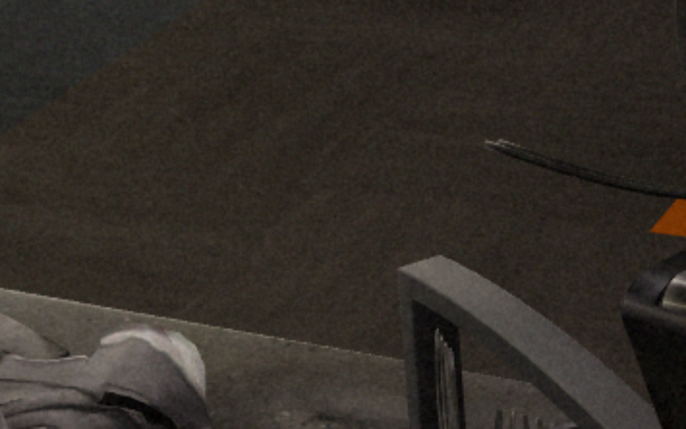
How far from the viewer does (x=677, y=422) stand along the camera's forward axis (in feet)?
1.332

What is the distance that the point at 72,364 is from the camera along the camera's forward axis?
947 millimetres

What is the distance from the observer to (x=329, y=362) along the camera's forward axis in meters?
1.029

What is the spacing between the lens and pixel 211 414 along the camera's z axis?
3.274ft

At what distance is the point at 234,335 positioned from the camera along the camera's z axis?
106.8 centimetres

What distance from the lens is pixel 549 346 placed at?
1.919ft

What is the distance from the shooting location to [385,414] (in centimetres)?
97.7

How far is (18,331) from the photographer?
3.578ft
